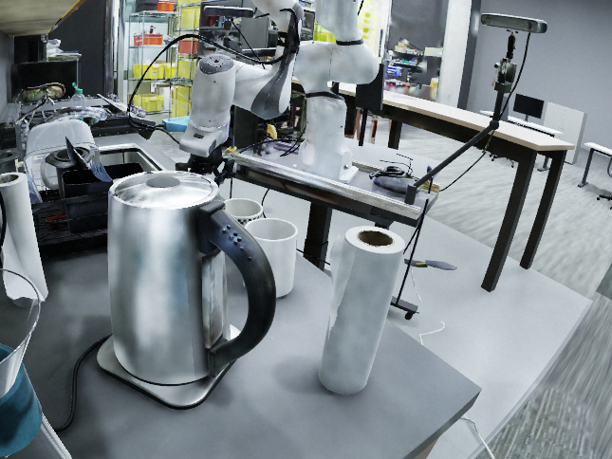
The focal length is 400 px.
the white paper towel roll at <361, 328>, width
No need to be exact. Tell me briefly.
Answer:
Somewhere near 6 cm.
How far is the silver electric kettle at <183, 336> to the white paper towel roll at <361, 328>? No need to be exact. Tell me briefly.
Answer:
That's roughly 19 cm.
